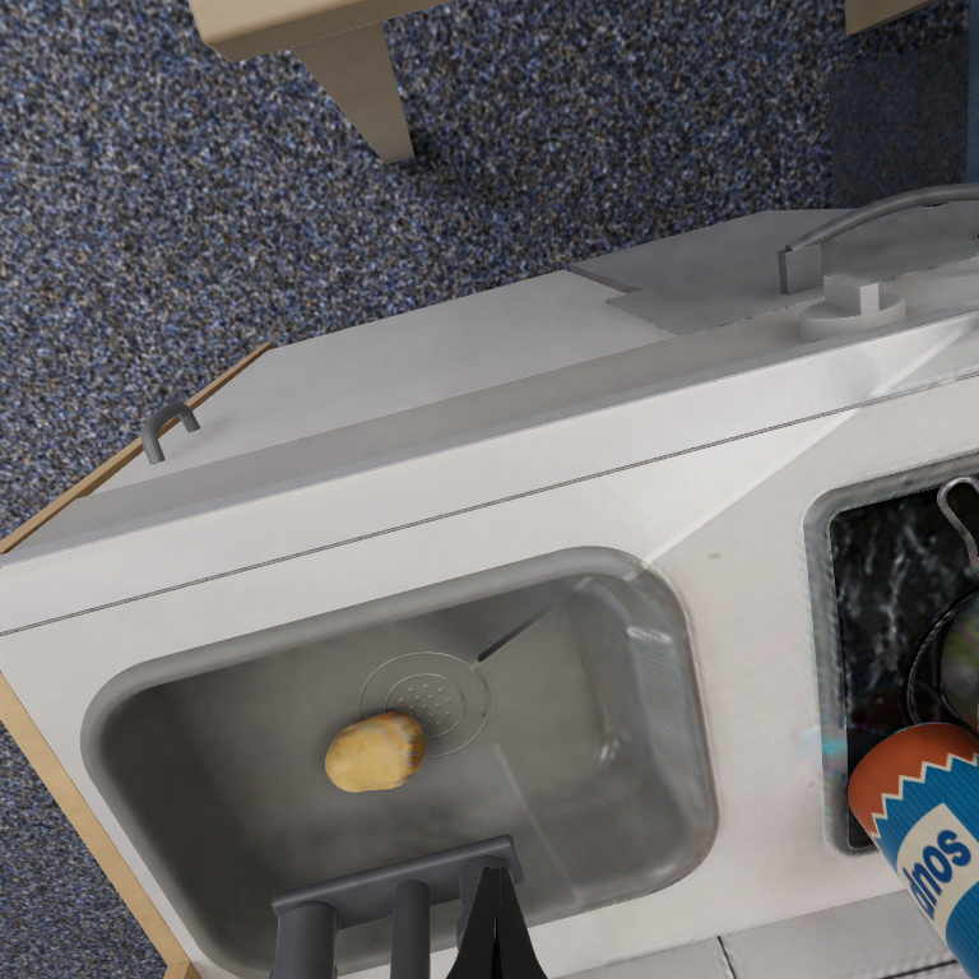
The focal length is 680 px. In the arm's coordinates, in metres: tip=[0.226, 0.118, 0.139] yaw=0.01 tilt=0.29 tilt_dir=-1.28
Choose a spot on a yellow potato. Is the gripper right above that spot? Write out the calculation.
Yellow potato: pixel (355, 760)
Spot straight below the gripper: (464, 560)
Gap right in the picture ≈ -0.053 m
Gap up in the picture ≈ -0.091 m
Picture right, in the arm's axes = (cos(yaw), sin(yaw)) = (cos(0.01), sin(0.01)) = (1.000, 0.010)
Picture up, in the arm's axes = (-sin(yaw), cos(yaw)) = (-0.010, 1.000)
Move = gap right · picture right + gap up · picture up = -0.053 · (1.000, 0.010) + (-0.091) · (-0.010, 1.000) = (-0.052, -0.092) m
Target = tip + move = (0.226, 0.118) + (-0.052, -0.092) = (0.174, 0.026) m
Length of the move = √((-0.052)² + (-0.092)²) = 0.106 m
Lined up (within 0.02 m)? 0.106 ≥ 0.02, so no
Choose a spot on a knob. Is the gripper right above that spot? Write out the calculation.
Knob: pixel (845, 302)
Spot straight below the gripper: (464, 560)
Gap right in the picture ≈ 0.143 m
Gap up in the picture ≈ 0.115 m
Picture right, in the arm's axes = (cos(yaw), sin(yaw)) = (cos(0.01), sin(0.01)) = (1.000, 0.010)
Picture up, in the arm's axes = (-sin(yaw), cos(yaw)) = (-0.010, 1.000)
Move = gap right · picture right + gap up · picture up = 0.143 · (1.000, 0.010) + 0.115 · (-0.010, 1.000) = (0.142, 0.116) m
Target = tip + move = (0.226, 0.118) + (0.142, 0.116) = (0.368, 0.234) m
Length of the move = √(0.142² + 0.116²) = 0.183 m
Lined up (within 0.02 m)? 0.183 ≥ 0.02, so no
